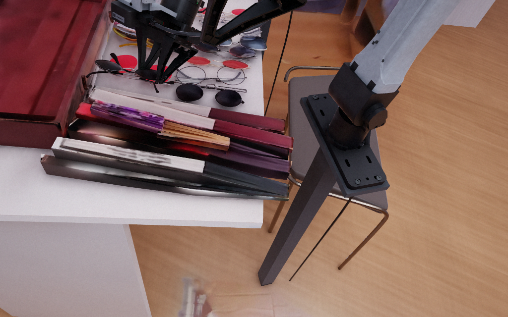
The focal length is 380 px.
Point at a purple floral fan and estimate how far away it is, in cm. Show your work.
Location: (222, 142)
Edges: (92, 104), (228, 149)
Size in the image = √((228 - 92)² + (149 - 104)²) = 143 px
Real size ≈ 20.3 cm
Distance = focal length × real size / size in the image = 380 × 20.3 / 143 = 53.9 cm
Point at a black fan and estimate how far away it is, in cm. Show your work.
Location: (152, 183)
Edges: (41, 163), (277, 200)
Size in the image = √((277 - 41)² + (200 - 163)²) = 239 px
Real size ≈ 33.9 cm
Distance = focal length × real size / size in the image = 380 × 33.9 / 239 = 53.9 cm
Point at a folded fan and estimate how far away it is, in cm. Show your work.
Location: (174, 167)
Edges: (51, 147), (289, 186)
Size in the image = √((289 - 51)² + (186 - 147)²) = 241 px
Real size ≈ 34.2 cm
Distance = focal length × real size / size in the image = 380 × 34.2 / 241 = 53.9 cm
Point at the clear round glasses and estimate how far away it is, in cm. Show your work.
Location: (183, 75)
Edges: (176, 75), (244, 75)
Size in the image = 244 - 176 = 68 px
Real size ≈ 12.8 cm
Distance = focal length × real size / size in the image = 380 × 12.8 / 68 = 71.5 cm
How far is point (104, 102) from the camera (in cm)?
55.7
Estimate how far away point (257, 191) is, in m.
0.576
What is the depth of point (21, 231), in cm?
59.8
